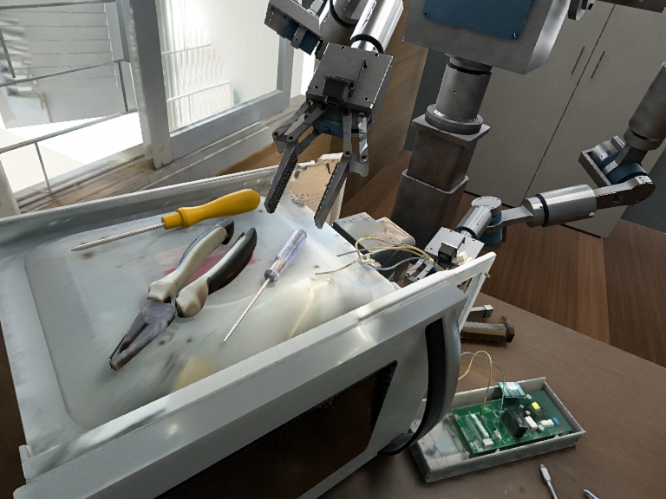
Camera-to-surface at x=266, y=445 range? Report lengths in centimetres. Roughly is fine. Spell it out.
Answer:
thirty-six centimetres
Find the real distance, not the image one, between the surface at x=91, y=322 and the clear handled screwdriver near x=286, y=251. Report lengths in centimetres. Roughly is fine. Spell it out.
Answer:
nineteen centimetres
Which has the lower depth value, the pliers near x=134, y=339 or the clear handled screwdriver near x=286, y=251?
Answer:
the pliers
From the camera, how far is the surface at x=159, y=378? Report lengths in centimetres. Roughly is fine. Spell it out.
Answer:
thirty-five centimetres
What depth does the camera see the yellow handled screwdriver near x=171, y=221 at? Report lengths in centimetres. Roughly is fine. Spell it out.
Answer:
forty-eight centimetres
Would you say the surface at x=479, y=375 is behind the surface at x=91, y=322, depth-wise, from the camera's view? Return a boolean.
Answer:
true
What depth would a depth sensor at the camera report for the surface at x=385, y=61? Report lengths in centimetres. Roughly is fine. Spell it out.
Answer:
fifty centimetres
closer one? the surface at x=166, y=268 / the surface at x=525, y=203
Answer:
the surface at x=166, y=268
